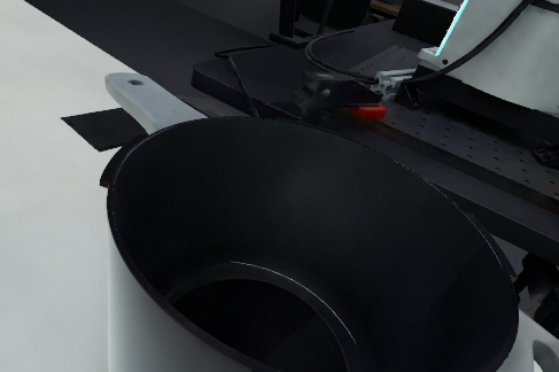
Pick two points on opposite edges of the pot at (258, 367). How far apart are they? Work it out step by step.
Real size ≈ 10.3 cm
Opposite edges: (108, 287), (514, 287)
Size in pixels = 514 - 108 = 406 px
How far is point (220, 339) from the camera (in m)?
0.152
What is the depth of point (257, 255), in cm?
18.8
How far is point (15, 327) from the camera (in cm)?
13.7
